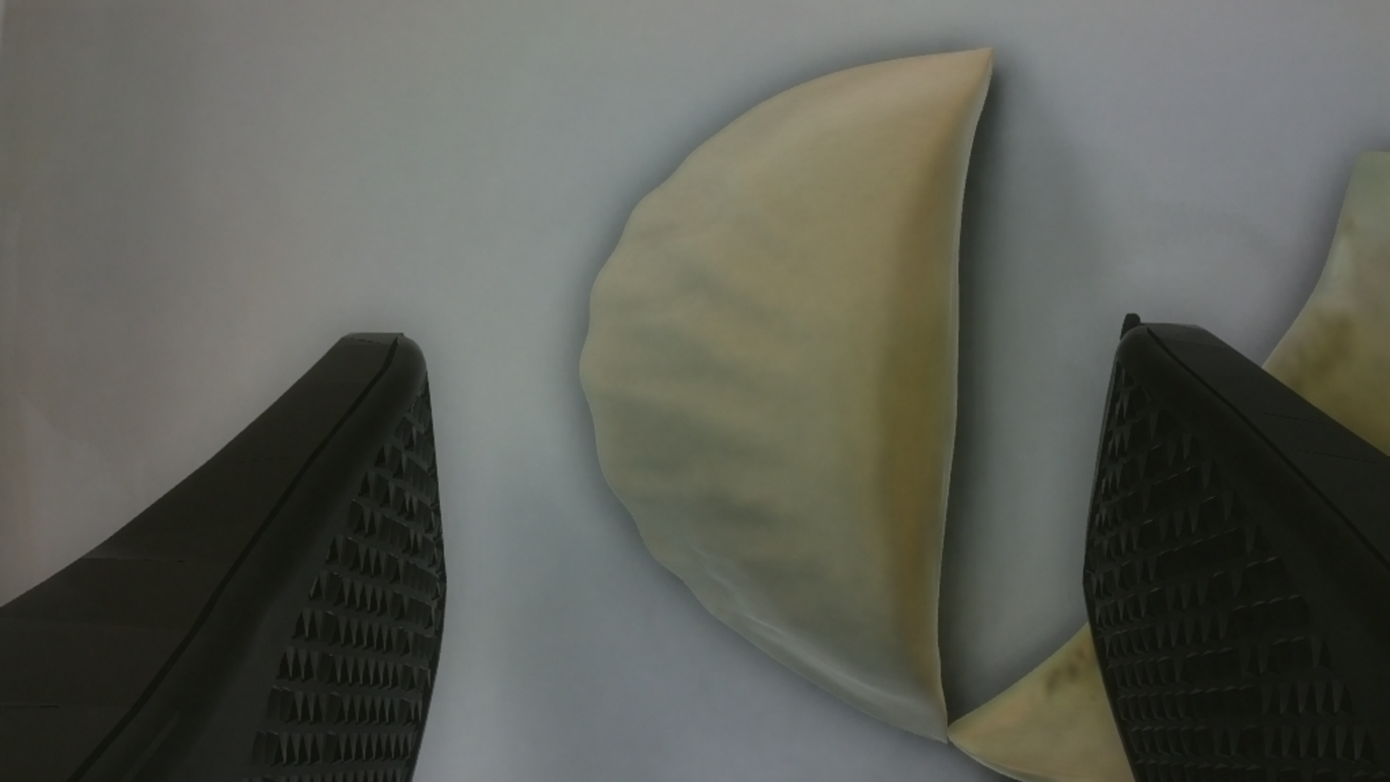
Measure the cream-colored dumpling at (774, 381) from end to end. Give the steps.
Physical span ≈ 4.8 cm
Edge pixels: (757, 646), (795, 86)
Span in the image = √((795 − 757)² + (646 − 86)²) = 561 px
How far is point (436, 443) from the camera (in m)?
0.135
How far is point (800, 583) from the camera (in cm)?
11.6
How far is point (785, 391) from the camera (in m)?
0.110
